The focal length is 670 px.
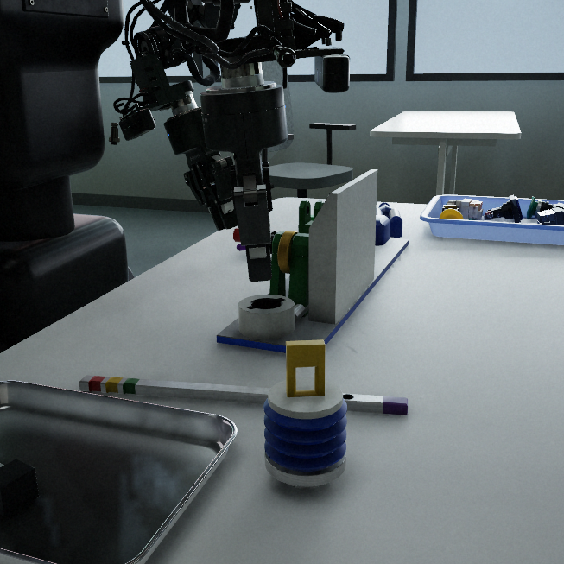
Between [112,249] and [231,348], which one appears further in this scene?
[112,249]

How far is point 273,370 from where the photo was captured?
0.64 metres

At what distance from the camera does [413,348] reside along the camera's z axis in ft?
2.23

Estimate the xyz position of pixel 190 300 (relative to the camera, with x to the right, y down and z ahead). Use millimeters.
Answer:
(-113, 22, 825)

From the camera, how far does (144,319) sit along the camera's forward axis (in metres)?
0.77

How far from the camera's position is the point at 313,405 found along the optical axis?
1.424 ft

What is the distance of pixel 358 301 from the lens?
793mm

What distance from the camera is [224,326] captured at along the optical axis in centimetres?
74.0

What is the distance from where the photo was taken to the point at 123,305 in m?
0.81

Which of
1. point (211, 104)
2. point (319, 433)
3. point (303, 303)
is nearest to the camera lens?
point (319, 433)

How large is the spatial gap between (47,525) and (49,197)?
0.55 meters

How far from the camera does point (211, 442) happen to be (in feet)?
1.67

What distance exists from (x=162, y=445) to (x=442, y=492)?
20.6 centimetres

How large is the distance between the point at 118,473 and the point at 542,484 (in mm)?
293

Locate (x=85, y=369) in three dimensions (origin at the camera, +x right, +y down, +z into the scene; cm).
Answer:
(-18.8, 8.3, 64.0)

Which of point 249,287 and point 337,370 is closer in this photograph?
point 337,370

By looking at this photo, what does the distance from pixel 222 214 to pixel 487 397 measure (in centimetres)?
52.4
